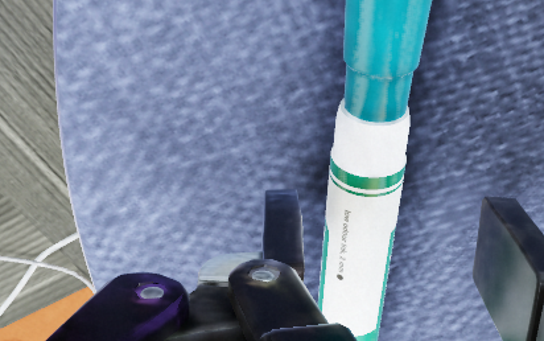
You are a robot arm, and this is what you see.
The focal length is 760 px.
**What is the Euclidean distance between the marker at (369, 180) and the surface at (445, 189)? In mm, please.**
33 mm

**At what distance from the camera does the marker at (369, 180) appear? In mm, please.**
169 mm

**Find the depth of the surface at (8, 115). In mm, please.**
1034 mm

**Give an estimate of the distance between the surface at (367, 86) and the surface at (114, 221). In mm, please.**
78 mm

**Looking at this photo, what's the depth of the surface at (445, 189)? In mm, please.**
193 mm

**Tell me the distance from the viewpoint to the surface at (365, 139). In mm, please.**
164 mm

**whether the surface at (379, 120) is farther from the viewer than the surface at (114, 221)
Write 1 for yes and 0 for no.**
0

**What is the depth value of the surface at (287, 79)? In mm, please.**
173 mm

